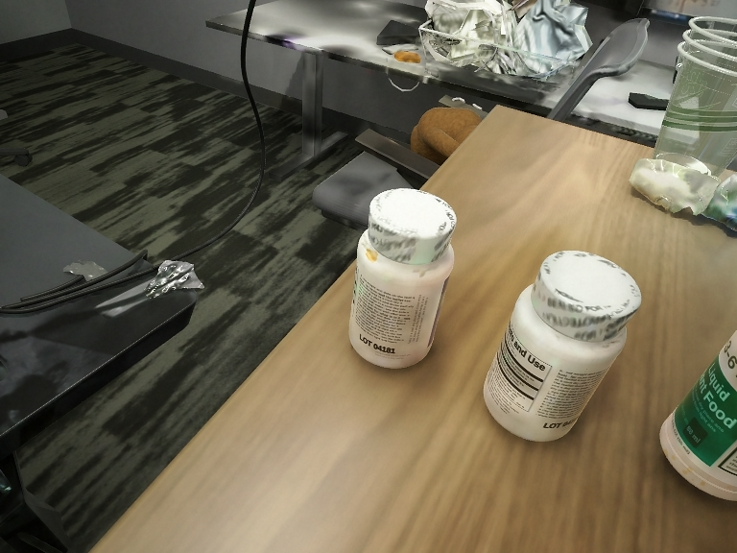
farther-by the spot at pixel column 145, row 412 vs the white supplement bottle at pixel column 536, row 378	121.0 cm
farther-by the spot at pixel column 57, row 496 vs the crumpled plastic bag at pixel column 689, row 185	82.1 cm
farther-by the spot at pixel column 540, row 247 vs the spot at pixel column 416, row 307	12.8 cm
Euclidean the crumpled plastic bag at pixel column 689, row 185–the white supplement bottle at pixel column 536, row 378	29.1 cm
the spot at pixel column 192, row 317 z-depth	171.3 cm
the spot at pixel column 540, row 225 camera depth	38.5 cm
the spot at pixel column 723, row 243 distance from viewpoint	39.2 cm
